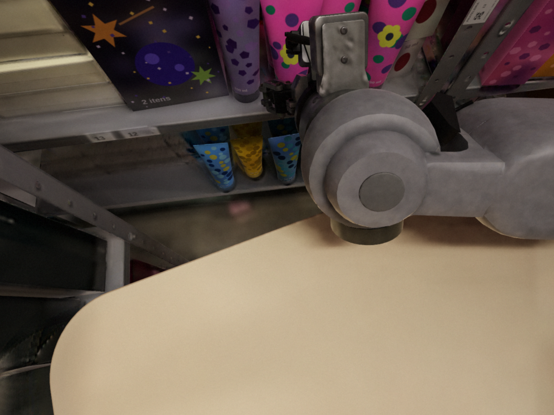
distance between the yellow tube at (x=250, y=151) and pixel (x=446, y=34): 44.8 cm
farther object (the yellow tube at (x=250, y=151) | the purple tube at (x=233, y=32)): The yellow tube
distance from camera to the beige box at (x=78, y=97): 54.8 cm
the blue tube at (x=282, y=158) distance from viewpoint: 78.3 cm
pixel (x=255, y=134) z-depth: 80.9 cm
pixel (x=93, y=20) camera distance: 40.7 cm
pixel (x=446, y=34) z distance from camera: 57.4 cm
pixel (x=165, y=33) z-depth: 44.3 cm
